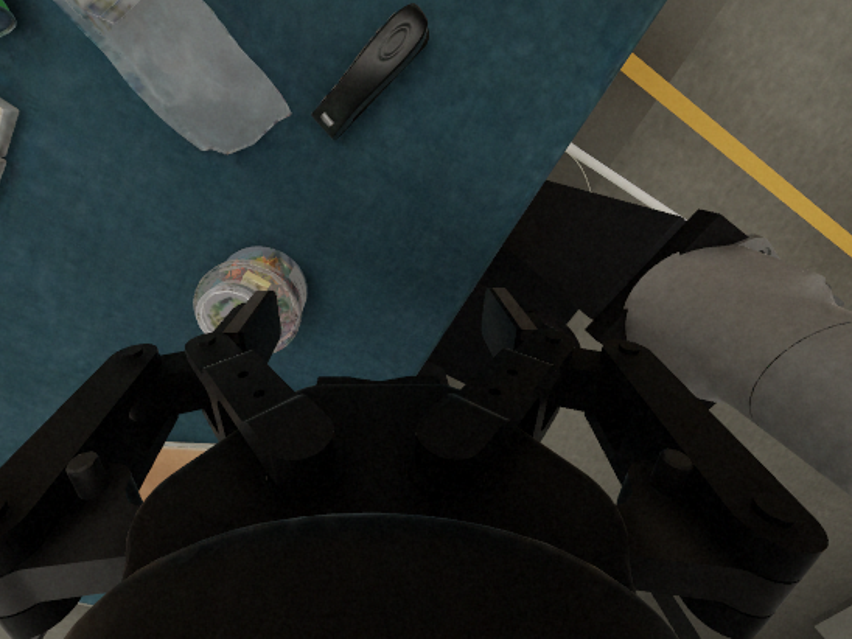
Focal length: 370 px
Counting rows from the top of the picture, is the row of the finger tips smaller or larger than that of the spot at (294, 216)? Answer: larger
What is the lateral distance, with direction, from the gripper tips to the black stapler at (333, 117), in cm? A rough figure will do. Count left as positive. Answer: 4
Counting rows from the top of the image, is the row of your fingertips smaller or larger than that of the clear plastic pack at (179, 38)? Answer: larger
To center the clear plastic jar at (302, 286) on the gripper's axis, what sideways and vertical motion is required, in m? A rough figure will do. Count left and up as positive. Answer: [0.08, -0.08]
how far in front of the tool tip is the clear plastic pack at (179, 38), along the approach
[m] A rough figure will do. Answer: 0.21
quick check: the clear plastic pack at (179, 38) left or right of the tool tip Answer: left
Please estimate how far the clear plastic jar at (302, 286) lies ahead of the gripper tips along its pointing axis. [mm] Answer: 217
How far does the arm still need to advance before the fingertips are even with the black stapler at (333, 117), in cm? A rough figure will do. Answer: 20
